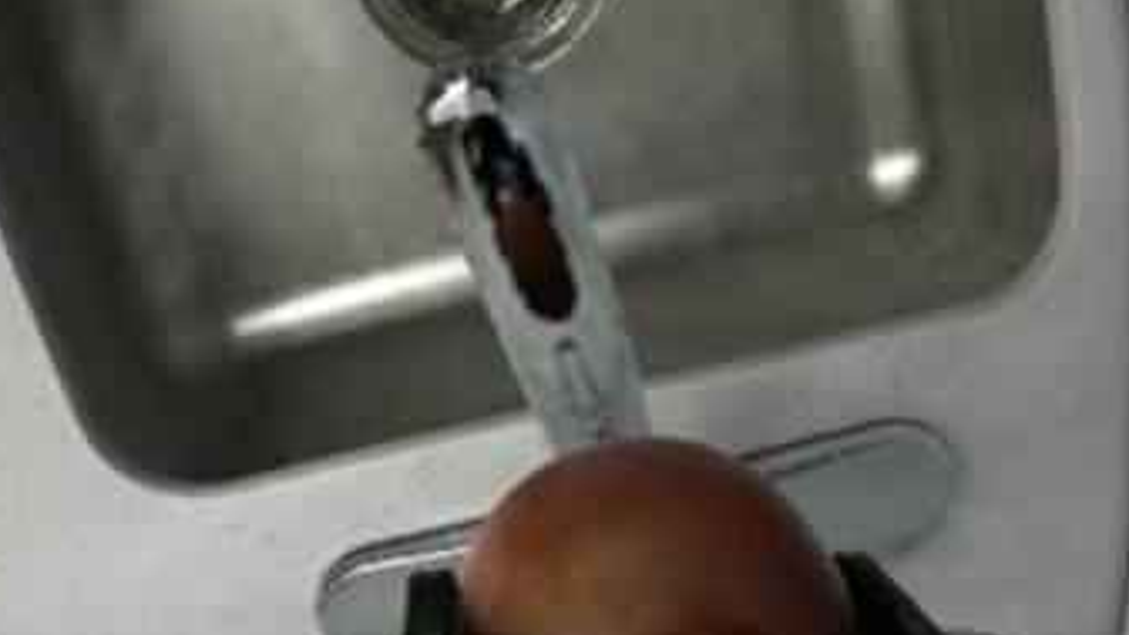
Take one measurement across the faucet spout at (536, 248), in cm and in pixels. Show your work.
Actual span ~ 2.4 cm
Edges: (471, 270), (596, 228)
Span in pixels = sqrt((596 - 471)**2 + (270 - 228)**2) = 132 px
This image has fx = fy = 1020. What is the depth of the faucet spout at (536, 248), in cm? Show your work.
Distance = focal length * actual span / span in pixels = 1020 * 2.4 / 132 = 18.5 cm
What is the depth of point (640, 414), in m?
0.229
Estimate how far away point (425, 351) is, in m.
0.473
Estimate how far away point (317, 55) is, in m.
0.444
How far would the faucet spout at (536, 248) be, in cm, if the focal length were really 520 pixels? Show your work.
Distance = focal length * actual span / span in pixels = 520 * 2.4 / 132 = 9.5 cm
